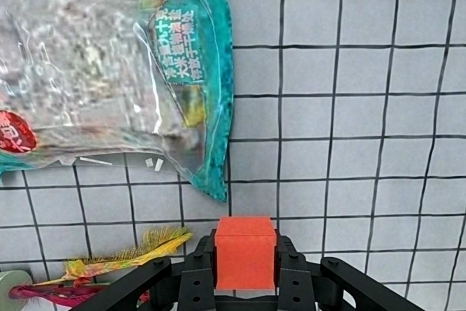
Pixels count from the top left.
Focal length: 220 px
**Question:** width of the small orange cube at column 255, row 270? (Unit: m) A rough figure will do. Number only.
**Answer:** 0.03

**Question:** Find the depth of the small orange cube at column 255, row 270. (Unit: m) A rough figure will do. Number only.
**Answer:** 0.13

